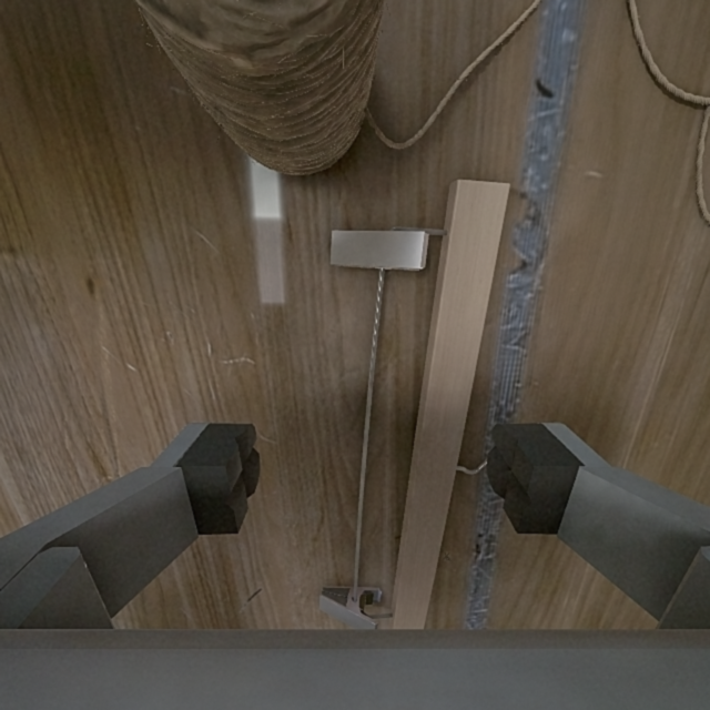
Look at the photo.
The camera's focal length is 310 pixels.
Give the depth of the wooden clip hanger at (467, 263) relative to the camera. Along the camera's viewing axis, the wooden clip hanger at (467, 263) is 166 millimeters out.
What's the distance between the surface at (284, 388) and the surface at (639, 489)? The vector from the surface at (284, 388) to the surface at (639, 489) has a length of 180 millimeters.
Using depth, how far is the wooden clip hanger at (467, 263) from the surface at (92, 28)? Going straight from the wooden clip hanger at (467, 263) to the surface at (92, 28) covers 210 millimeters.
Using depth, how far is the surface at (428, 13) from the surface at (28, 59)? The direct distance between the surface at (428, 13) and the surface at (28, 59) works out to 190 millimeters.
